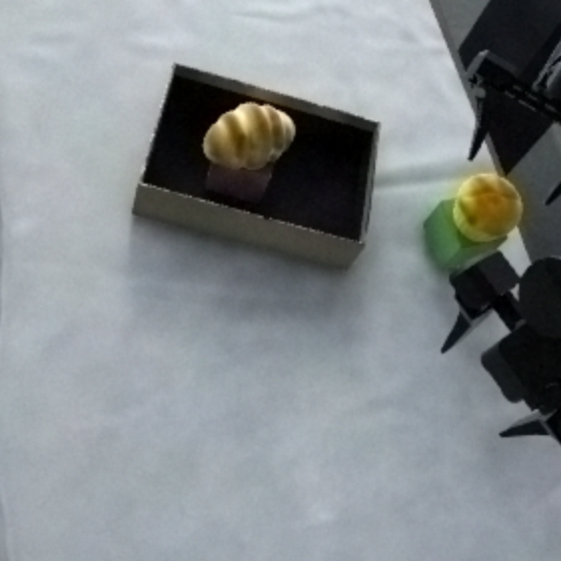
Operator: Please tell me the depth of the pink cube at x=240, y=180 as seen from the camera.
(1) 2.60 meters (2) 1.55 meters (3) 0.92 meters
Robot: (3) 0.92 meters
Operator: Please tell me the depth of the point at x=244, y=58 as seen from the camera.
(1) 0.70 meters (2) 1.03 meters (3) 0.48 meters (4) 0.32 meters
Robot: (2) 1.03 meters
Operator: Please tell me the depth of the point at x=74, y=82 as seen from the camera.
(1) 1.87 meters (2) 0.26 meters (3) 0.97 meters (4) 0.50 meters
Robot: (3) 0.97 meters
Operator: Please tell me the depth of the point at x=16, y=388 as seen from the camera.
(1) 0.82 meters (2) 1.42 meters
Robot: (1) 0.82 meters
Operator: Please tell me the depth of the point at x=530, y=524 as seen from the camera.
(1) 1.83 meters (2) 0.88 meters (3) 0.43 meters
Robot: (2) 0.88 meters
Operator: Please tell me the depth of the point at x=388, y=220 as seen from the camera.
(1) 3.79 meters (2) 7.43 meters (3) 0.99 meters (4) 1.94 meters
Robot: (3) 0.99 meters
